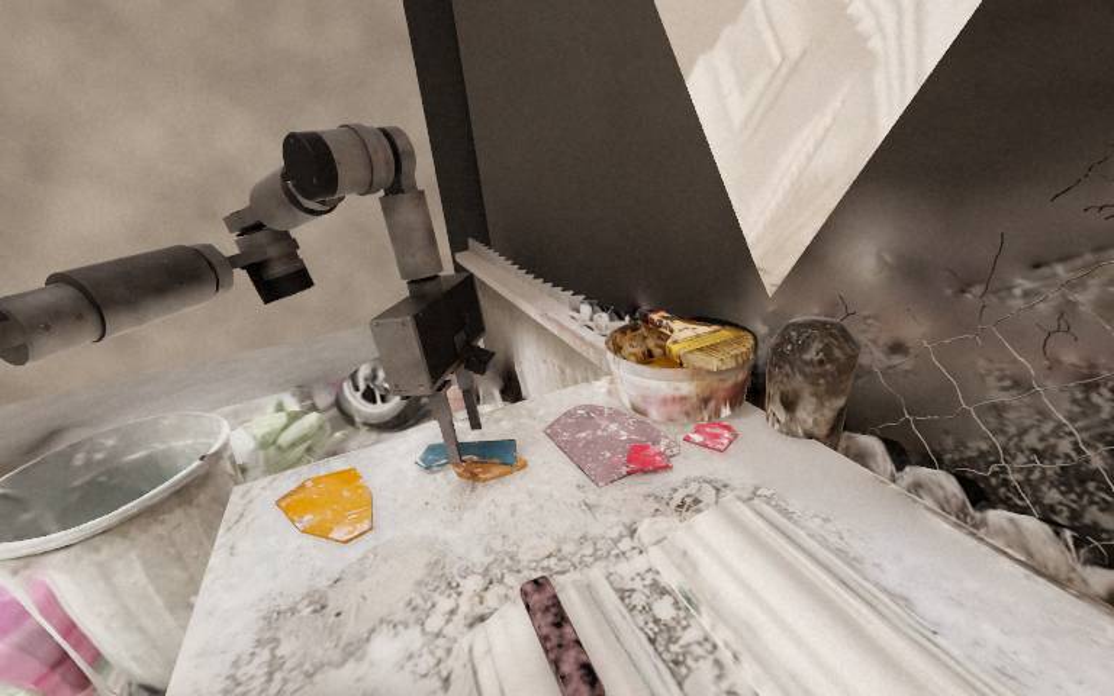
real length of the dark mottled cylinder in millimeters?
At full length, the dark mottled cylinder measures close to 138 mm.
i need the depth for the dark mottled cylinder
Report lengths in millimeters.
The estimated depth of the dark mottled cylinder from the camera is 508 mm.
